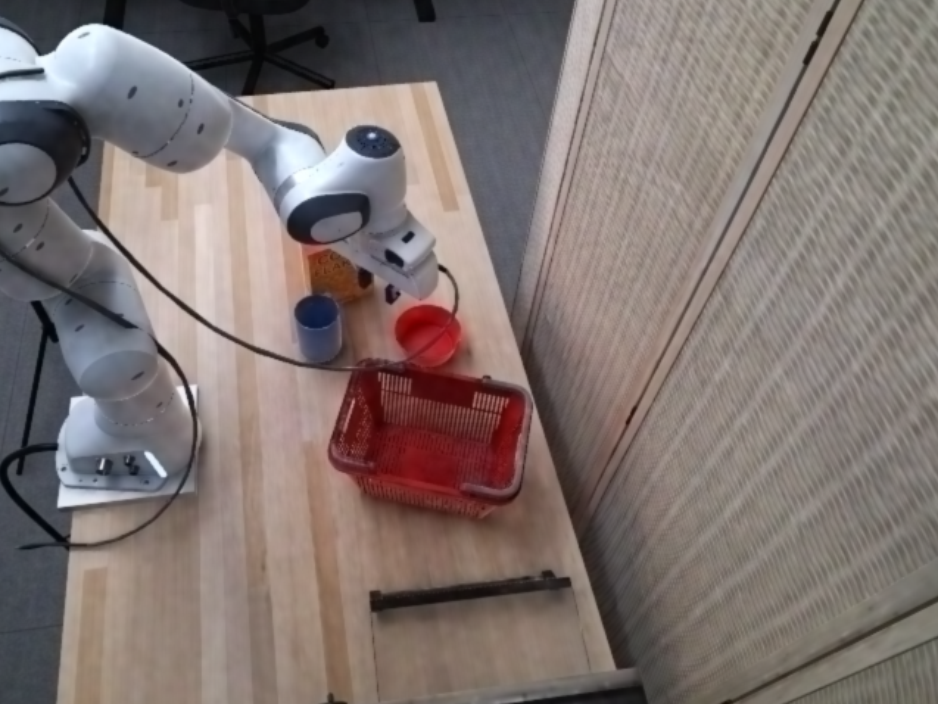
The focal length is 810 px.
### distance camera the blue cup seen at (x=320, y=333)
136 centimeters

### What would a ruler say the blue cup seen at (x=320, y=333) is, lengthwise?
12 centimeters

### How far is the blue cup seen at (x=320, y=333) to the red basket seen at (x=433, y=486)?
36 centimeters

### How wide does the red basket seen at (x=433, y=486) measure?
28 centimeters

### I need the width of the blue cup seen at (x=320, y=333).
8 centimeters

